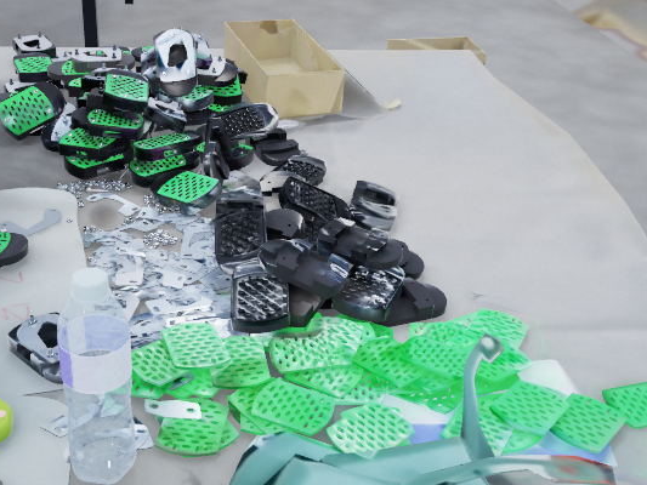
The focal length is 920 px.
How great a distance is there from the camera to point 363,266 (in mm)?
1115

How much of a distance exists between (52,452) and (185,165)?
0.57 metres

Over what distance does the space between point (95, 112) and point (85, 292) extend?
682 mm

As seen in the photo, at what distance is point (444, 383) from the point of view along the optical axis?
963 mm

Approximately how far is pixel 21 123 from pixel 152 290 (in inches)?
19.46

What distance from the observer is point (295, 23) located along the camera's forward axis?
1804 millimetres

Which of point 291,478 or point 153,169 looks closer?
point 291,478

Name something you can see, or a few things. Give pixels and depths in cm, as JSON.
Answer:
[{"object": "plastic water bottle", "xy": [85, 374], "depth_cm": 76.3}, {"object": "green plate", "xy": [525, 408], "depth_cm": 95.1}, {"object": "silver metal plate", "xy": [153, 214], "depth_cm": 126.2}, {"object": "open cardboard box", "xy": [288, 69], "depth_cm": 179.5}]

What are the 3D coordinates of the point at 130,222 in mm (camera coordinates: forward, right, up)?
(1247, -264, 27)

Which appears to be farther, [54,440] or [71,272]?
[71,272]

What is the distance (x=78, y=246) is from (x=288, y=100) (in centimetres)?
52.1

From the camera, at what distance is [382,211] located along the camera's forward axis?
127.7 centimetres

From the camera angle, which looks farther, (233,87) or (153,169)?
(233,87)

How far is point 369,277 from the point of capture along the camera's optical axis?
1.10 m

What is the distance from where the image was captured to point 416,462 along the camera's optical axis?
86.0 cm

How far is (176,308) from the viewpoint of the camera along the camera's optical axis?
1.07m

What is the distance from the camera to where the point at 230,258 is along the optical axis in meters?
1.13

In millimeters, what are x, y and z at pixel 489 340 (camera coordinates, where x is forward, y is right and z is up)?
(911, 164, -96)
